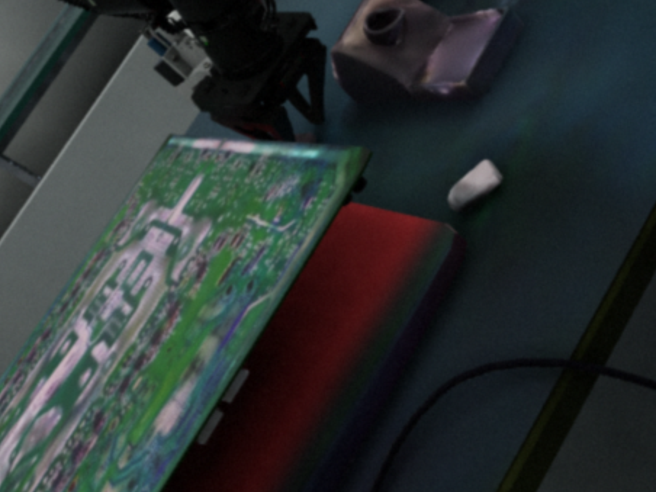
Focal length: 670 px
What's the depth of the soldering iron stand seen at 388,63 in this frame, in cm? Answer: It's 49.8 centimeters away.
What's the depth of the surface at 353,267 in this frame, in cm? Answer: It's 42.9 centimeters away.
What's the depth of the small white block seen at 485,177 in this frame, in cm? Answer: It's 38.2 centimeters away.
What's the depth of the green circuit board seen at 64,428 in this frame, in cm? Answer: It's 43.5 centimeters away.
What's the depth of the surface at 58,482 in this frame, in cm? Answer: It's 39.7 centimeters away.
